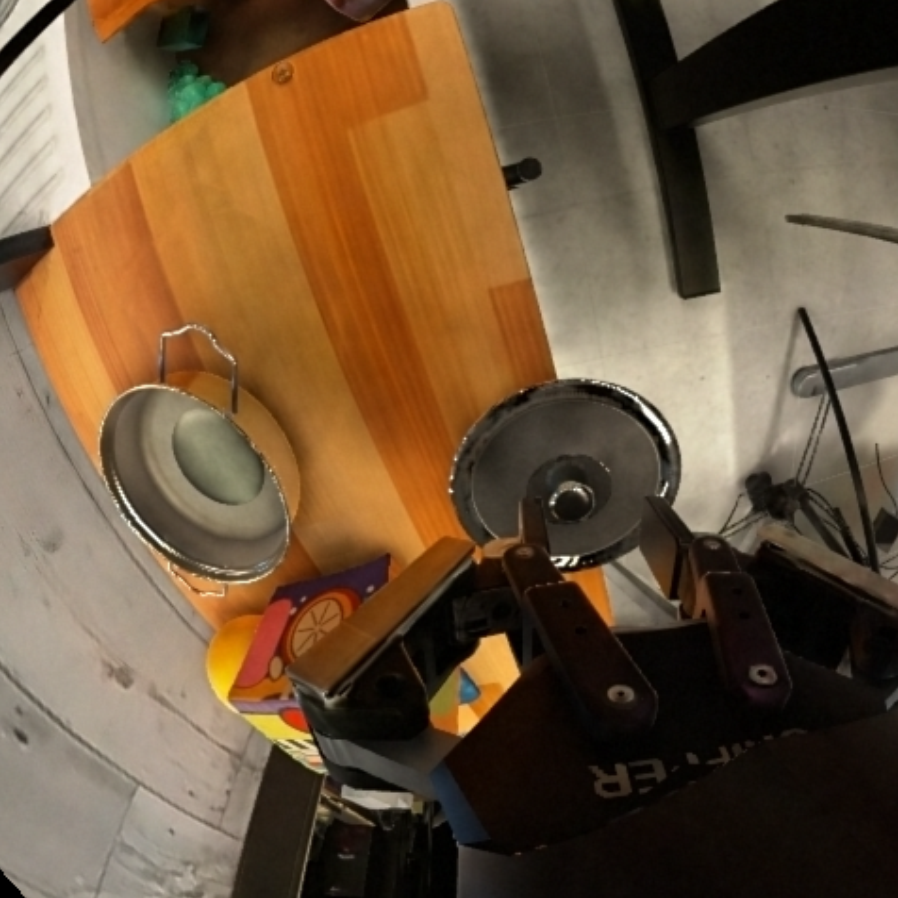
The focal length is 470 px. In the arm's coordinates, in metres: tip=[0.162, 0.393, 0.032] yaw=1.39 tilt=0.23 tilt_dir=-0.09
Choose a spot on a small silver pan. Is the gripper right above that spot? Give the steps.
Small silver pan: pixel (180, 432)
Where the gripper would land: (583, 488)
Error right in the image ≈ -0.179 m
Error up in the image ≈ 0.020 m
Image right, in the arm's axes = (cos(yaw), sin(yaw)) = (cos(1.39), sin(1.39)) = (0.180, 0.984)
Image up, in the arm's axes = (-sin(yaw), cos(yaw)) = (-0.984, 0.180)
Move = error right × image right + error up × image up = -0.179 × (0.180, 0.984) + 0.020 × (-0.984, 0.180) = (-0.052, -0.173) m
Target = tip + move = (0.162, 0.393) + (-0.052, -0.173) = (0.110, 0.220) m
Length of the move = √((-0.052)² + (-0.173)²) = 0.181 m
Lined up (within 0.02 m)? 0.181 ≥ 0.02, so no
